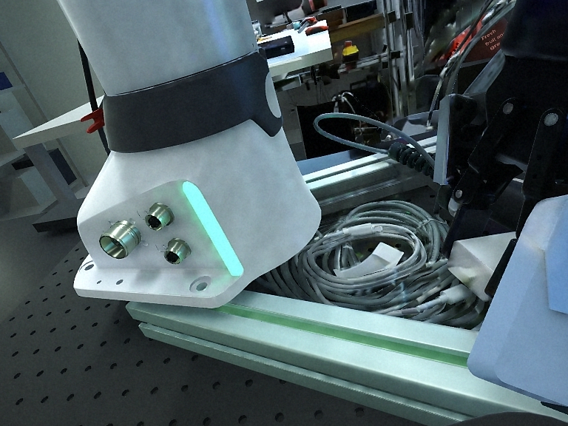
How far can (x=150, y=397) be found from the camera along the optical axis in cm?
25.6

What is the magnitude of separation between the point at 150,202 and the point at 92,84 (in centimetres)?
10.9

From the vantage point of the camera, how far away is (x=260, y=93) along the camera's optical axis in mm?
228

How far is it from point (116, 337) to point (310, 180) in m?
0.251

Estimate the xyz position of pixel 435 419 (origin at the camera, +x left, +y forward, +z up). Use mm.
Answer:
(-81, 185, -110)

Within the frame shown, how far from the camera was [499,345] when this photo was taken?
12.8 cm

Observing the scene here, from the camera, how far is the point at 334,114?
0.391 meters

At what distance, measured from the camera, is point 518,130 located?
18.7cm

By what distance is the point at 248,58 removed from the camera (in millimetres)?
216

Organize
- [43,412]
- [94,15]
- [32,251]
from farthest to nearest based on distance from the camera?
[32,251] → [43,412] → [94,15]

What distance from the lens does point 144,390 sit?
10.34 inches

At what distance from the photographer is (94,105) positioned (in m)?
0.270

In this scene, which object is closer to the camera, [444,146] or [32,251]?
[444,146]

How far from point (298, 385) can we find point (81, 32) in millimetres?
254

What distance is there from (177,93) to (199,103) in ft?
0.042

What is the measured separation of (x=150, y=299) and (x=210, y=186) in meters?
0.104

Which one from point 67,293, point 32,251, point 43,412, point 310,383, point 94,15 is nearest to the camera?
point 94,15

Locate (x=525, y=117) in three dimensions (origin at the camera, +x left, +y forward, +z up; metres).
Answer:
(-0.128, 0.184, 0.051)

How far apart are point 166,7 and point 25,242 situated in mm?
601

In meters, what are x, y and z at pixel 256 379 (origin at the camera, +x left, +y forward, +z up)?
(0.020, 0.246, -0.117)

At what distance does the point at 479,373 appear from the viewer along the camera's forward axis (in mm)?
133

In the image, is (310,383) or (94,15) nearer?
(94,15)
